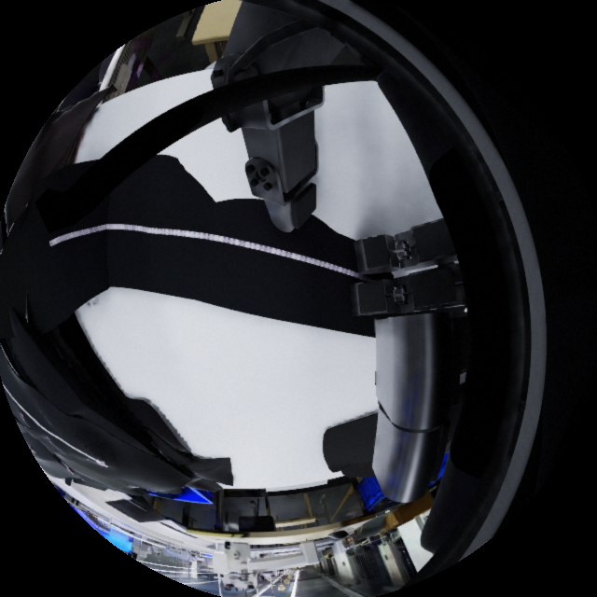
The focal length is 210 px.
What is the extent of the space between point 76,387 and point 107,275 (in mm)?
122

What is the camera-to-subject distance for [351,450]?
0.238 metres

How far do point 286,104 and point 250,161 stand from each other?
0.099ft

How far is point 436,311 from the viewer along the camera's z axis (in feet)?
0.611

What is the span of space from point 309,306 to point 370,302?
46 mm

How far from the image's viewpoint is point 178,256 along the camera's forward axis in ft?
0.423

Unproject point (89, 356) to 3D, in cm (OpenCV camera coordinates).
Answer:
(-21.8, 6.1, 13.8)

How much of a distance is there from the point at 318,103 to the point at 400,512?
5.526 ft

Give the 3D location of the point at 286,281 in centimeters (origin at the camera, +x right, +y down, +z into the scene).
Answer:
(-0.8, -1.2, 14.9)

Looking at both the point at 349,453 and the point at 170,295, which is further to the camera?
the point at 349,453

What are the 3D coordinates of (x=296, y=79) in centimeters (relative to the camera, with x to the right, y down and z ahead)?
(0.0, -2.0, 1.2)

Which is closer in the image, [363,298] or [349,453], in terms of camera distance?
[363,298]

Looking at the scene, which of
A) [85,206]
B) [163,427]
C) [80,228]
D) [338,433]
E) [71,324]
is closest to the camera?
[85,206]

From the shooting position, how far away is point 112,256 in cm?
11.7

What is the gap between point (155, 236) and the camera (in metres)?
0.120

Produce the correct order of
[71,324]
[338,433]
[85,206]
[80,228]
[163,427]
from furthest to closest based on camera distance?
[338,433], [163,427], [71,324], [80,228], [85,206]

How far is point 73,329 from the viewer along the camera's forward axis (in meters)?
0.126

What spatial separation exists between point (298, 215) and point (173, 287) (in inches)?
3.96

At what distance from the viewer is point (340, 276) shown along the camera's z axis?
156mm

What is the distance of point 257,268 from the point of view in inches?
5.61

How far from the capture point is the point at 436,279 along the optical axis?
0.353 ft

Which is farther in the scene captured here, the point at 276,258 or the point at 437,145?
the point at 276,258

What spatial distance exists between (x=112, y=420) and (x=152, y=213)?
21.7cm
